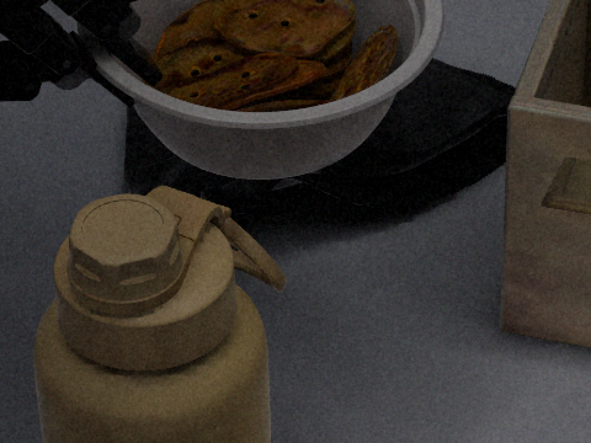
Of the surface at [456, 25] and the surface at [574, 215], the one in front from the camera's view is the surface at [574, 215].
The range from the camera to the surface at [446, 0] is 1.58 m.
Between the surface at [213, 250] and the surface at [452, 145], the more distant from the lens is the surface at [452, 145].
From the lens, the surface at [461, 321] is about 1.38 m away.
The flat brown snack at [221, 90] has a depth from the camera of 1.21 m.
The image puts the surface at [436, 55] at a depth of 1.54 m.
